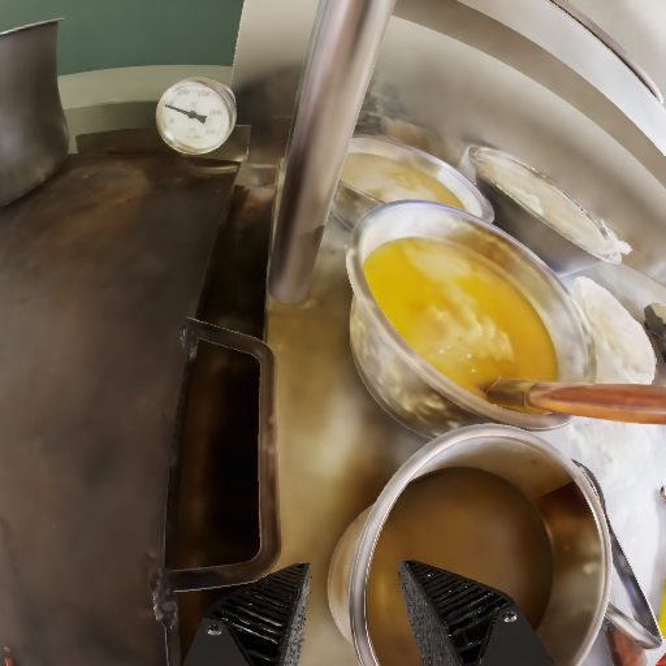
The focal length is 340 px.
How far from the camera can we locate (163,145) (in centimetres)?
36.9

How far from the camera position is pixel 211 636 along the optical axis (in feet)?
0.198

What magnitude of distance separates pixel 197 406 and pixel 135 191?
0.850 feet

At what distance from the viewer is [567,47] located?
0.122 metres

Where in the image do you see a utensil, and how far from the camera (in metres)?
(601,397), 0.143 metres

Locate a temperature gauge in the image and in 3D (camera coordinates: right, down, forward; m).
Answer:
(199, 119), at (-0.144, -0.231, 0.292)

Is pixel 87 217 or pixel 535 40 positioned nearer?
pixel 535 40

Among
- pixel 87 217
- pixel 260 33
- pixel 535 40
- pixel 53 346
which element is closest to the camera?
pixel 535 40

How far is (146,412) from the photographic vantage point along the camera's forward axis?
187mm

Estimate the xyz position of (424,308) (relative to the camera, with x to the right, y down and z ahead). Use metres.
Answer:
(0.069, -0.018, 0.248)

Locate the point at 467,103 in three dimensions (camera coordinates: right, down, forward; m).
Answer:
(0.260, -0.444, 0.508)

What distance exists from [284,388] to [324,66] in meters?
0.219

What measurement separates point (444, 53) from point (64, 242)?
2.109 feet

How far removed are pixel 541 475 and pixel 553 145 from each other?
75.2 centimetres

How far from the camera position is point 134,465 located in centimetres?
16.5

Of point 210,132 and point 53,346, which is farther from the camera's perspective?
point 210,132

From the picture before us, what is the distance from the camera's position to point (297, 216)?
0.229 metres

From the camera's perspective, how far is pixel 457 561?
0.143 metres

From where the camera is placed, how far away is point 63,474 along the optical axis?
14.5 centimetres
